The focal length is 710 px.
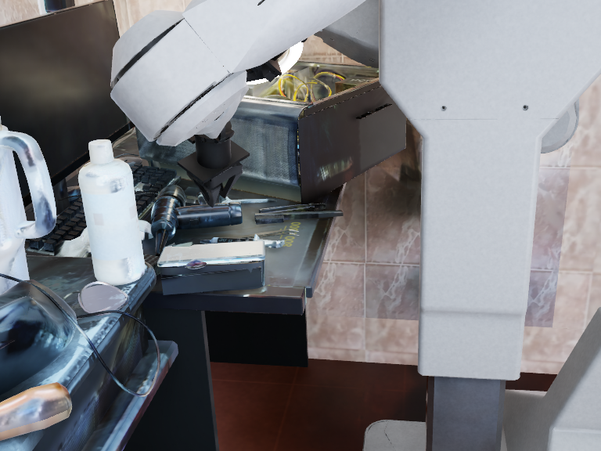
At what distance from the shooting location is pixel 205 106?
0.62 metres

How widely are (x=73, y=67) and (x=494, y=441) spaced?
3.294 ft

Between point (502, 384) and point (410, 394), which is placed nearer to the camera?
point (502, 384)

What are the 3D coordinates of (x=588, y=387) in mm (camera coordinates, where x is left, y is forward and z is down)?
(-456, 1123, 256)

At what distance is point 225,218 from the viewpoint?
4.200ft

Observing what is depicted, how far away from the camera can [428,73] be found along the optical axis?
0.93 meters

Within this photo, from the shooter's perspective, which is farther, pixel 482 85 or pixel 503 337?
pixel 503 337

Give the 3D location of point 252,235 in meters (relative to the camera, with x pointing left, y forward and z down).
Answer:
(0.085, 1.250, 0.017)

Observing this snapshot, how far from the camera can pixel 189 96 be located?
0.61 m

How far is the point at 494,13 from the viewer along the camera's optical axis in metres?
0.89

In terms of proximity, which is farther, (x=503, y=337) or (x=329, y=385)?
(x=329, y=385)

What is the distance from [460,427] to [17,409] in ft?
2.45

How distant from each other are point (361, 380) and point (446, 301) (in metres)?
1.14

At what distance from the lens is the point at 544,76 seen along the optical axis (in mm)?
907

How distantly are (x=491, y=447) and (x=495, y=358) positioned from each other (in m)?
0.19

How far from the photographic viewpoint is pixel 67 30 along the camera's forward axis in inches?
51.72

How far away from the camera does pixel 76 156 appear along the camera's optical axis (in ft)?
4.38
